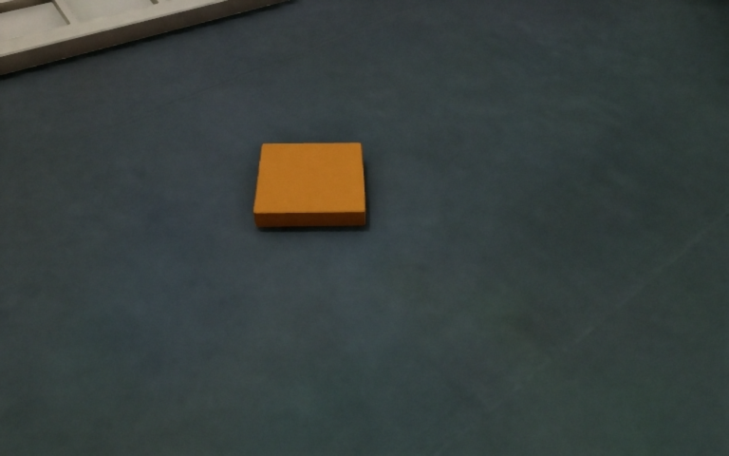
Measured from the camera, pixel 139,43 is twenty-one centimetres away.
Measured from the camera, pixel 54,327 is thirteen centimetres away.
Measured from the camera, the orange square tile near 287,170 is fifteen centimetres away.
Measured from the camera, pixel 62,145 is seventeen centimetres away.
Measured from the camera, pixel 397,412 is eleven centimetres away.
